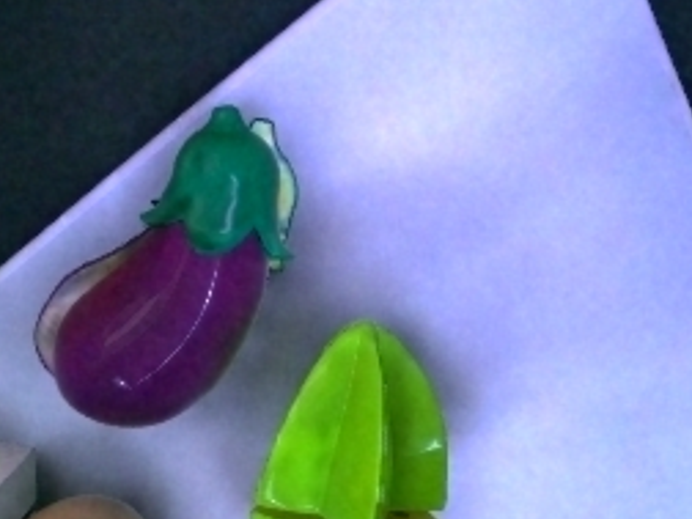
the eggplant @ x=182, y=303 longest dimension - 7 centimeters.
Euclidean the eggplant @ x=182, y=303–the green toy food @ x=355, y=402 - 4 centimeters.
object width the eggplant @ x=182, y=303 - 3 centimeters.
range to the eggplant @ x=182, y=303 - 10 centimeters.
